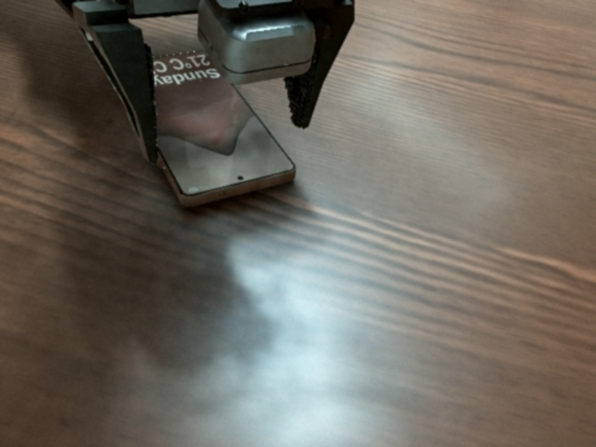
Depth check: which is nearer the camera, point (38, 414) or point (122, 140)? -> point (38, 414)
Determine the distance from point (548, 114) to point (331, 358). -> 30.6 cm
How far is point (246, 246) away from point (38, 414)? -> 13.5 cm
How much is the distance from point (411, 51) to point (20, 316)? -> 39.2 cm
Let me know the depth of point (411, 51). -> 52.0 cm
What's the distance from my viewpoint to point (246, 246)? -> 33.0 cm
